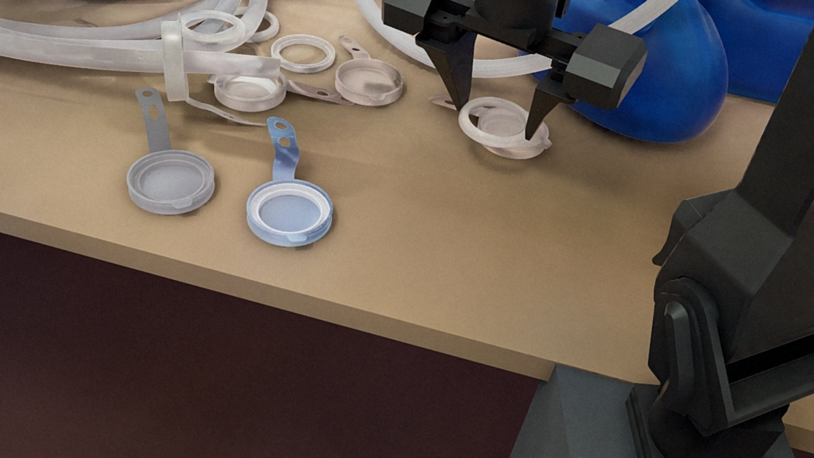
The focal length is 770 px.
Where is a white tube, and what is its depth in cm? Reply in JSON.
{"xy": [105, 53], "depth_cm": 59.5}
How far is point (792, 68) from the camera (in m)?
0.725
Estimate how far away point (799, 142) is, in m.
0.319
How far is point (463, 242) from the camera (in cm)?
56.5
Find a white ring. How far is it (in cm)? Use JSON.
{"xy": [310, 68], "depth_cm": 69.8}
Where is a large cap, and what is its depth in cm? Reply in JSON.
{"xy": [159, 128], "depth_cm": 57.0}
